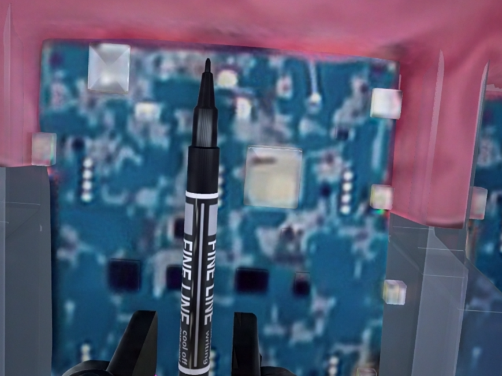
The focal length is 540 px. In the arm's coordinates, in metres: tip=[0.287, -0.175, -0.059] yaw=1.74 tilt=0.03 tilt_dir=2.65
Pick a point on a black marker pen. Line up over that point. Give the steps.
Black marker pen: pixel (197, 201)
Spot straight below the gripper: (196, 333)
Offset right in the picture ≈ -0.001 m
Offset up in the picture ≈ 0.042 m
Picture right, in the arm's axes = (cos(yaw), sin(yaw)) = (cos(1.74), sin(1.74)) = (-0.168, 0.986)
Picture up, in the arm's axes = (-sin(yaw), cos(yaw)) = (-0.986, -0.168)
Move = offset right · picture right + offset up · picture up = -0.001 · (-0.168, 0.986) + 0.042 · (-0.986, -0.168) = (-0.041, -0.008) m
Target = tip + move = (0.287, -0.175) + (-0.041, -0.008) = (0.246, -0.183) m
Distance to move = √((-0.041)² + (-0.008)²) = 0.042 m
Lined up before the move (within 0.02 m)? 0.042 ≥ 0.02, so no
